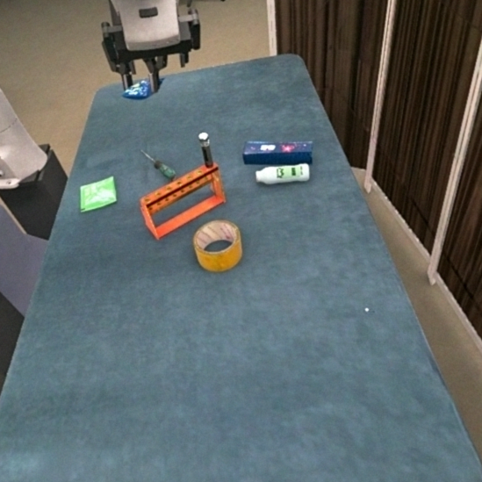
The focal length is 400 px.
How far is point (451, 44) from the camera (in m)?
0.987
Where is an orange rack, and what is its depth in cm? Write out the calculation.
Pixel: (149, 208)
Edge pixels: (145, 221), (221, 180)
Apparent size = sqrt((221 - 145)**2 + (221 - 180)**2) = 86 px
Real size ~ 18.3 cm
Distance from the camera = focal length * real size / apparent size = 400 * 18.3 / 86 = 85.1 cm
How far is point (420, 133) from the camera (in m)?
1.272
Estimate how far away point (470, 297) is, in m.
1.234
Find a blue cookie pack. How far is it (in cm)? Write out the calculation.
Pixel: (142, 89)
Edge pixels: (124, 97), (149, 87)
Apparent size = sqrt((149 - 124)**2 + (97 - 87)**2) = 27 px
Real size ~ 5.3 cm
Distance from the camera = focal length * real size / apparent size = 400 * 5.3 / 27 = 78.5 cm
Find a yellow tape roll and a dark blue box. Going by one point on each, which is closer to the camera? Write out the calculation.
Yellow tape roll: pixel (200, 238), depth ~ 80.2 cm
Dark blue box: pixel (256, 149), depth ~ 96.3 cm
Depths: 80.2 < 96.3
Closer: yellow tape roll
